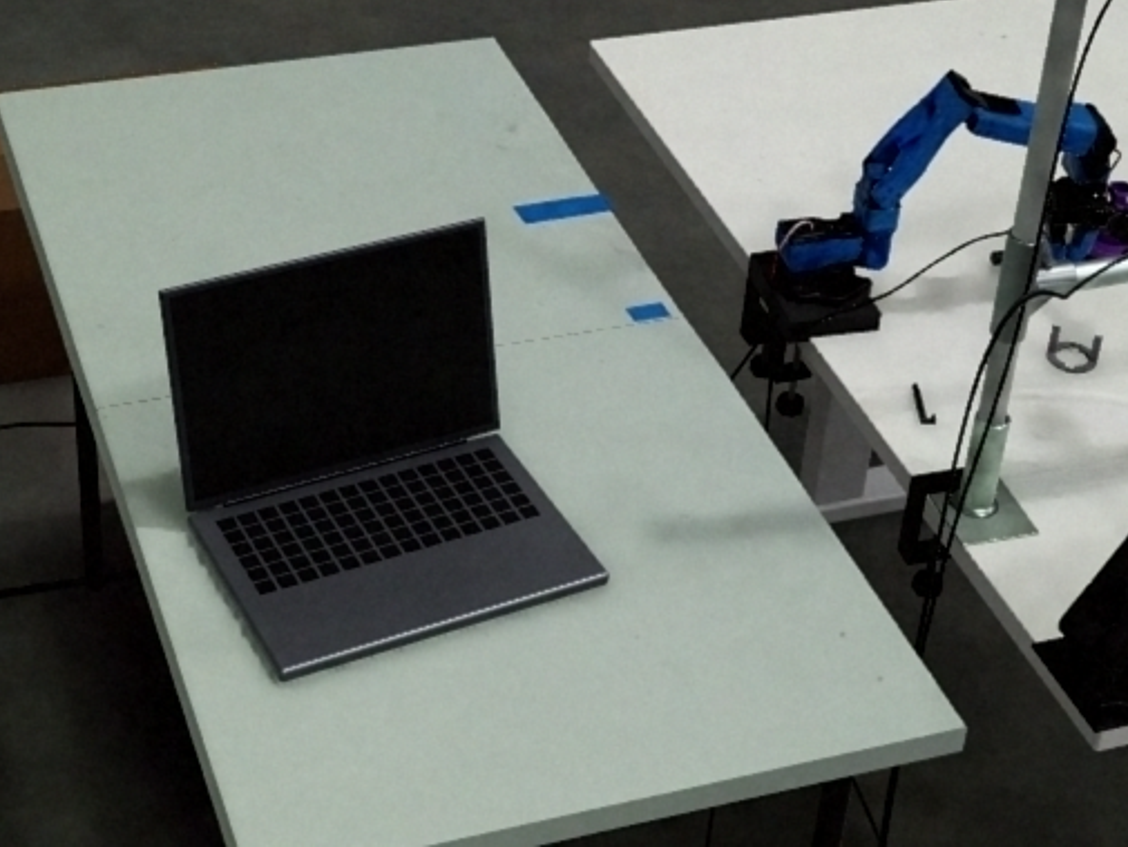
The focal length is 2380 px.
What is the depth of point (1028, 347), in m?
2.427
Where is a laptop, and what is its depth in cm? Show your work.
Pixel: (266, 363)
Endpoints: (309, 257), (425, 638)
Size in the image = sqrt((425 - 309)**2 + (638 - 257)**2) = 398 px
Physical size ~ 34.8 cm
Distance = focal length * physical size / size in the image = 2380 * 34.8 / 398 = 208.1 cm
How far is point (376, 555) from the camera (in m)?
2.079
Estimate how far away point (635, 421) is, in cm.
228.6
